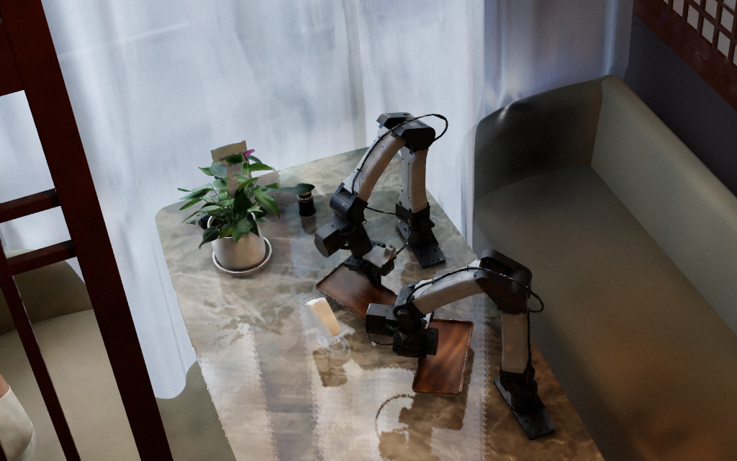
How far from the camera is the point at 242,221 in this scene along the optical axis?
3169 millimetres

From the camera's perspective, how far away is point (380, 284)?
3156 mm

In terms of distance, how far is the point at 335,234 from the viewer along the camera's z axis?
3.03 m

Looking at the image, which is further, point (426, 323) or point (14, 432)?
point (14, 432)

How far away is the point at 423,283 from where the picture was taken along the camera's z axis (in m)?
2.70

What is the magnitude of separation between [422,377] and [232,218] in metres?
0.70

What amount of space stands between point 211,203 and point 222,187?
0.170 ft

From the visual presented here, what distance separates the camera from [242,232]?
3137mm

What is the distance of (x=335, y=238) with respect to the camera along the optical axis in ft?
9.95

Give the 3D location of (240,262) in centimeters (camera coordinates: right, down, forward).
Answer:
(-33.7, 8.5, 324.7)

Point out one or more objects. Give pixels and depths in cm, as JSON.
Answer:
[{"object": "clear napkin holder", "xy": [341, 348], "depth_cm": 304.0}, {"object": "plant pot saucer", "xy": [267, 244], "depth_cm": 333.3}, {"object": "potted plant", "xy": [224, 226], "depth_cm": 318.1}]

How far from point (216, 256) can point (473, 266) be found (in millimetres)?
906

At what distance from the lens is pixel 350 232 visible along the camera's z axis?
3.02 m

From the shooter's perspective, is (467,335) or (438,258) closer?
(467,335)

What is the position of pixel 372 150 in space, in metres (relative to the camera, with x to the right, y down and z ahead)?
(0.010, -0.196, 2.997)

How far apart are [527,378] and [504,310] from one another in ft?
0.75

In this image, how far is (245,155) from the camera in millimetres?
3194

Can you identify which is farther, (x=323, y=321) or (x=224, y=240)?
(x=224, y=240)
